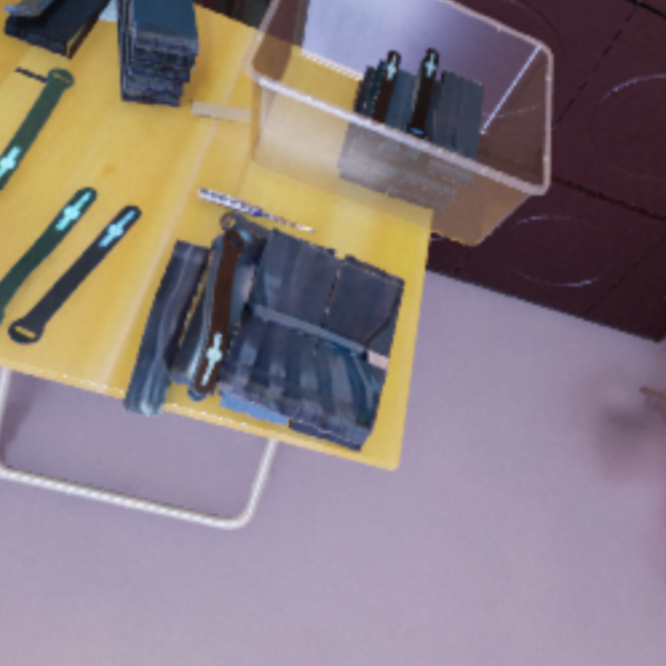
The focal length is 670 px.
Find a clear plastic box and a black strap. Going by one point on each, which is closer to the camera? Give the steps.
Clear plastic box: pixel (314, 135), depth ≈ 75.0 cm
Black strap: pixel (41, 311), depth ≈ 63.4 cm
Depths: 63.4 < 75.0
Closer to the camera: black strap
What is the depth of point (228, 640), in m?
1.02
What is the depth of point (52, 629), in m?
0.95
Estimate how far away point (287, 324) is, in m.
0.65
